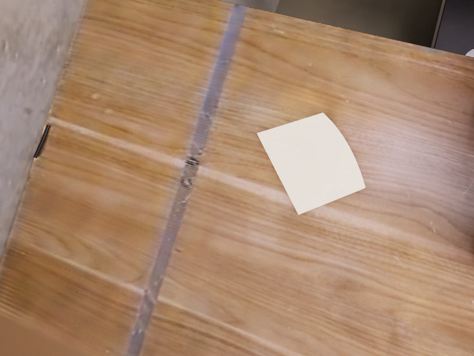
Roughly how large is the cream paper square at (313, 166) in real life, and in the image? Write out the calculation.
Physical span ≈ 10.7 cm
Opposite edges: (295, 120), (328, 202)
Span in pixels = √((328 - 295)² + (202 - 120)²) = 88 px
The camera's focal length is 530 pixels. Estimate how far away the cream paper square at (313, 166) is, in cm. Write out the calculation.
Distance from the camera = focal length × physical span / span in pixels = 530 × 10.7 / 88 = 64.4 cm
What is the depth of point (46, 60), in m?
0.719
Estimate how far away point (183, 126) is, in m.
0.693
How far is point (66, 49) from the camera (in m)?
0.749
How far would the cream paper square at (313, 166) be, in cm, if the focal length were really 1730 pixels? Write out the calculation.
Distance from the camera = focal length × physical span / span in pixels = 1730 × 10.7 / 88 = 210.4 cm
